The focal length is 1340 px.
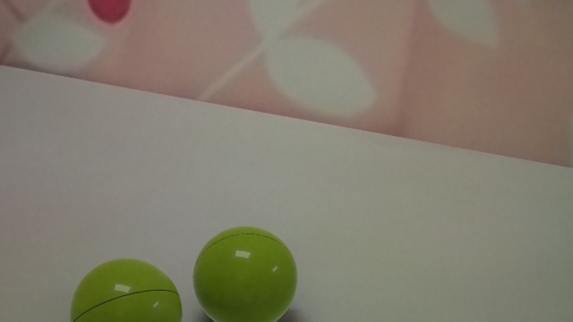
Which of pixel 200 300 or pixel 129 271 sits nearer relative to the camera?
pixel 129 271

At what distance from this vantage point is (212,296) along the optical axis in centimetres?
43.1

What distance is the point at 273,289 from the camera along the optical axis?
43.0 centimetres

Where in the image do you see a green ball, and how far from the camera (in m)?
(255, 269), 0.428 m

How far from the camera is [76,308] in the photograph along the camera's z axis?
0.407 metres

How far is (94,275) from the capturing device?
0.409m

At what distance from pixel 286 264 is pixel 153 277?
4.9cm

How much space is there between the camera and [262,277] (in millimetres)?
428

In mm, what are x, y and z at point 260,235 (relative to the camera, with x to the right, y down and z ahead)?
(-9, 24, 436)

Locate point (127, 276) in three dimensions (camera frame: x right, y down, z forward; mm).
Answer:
(-48, 35, 405)

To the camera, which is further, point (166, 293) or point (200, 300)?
point (200, 300)

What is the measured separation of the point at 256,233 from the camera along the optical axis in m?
0.437

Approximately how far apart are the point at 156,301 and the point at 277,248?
0.050 meters

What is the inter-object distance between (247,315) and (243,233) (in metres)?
0.027

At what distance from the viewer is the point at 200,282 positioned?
1.425ft

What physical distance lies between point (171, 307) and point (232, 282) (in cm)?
2.7

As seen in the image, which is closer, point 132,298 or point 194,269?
point 132,298

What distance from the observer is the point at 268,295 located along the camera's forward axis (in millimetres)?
429
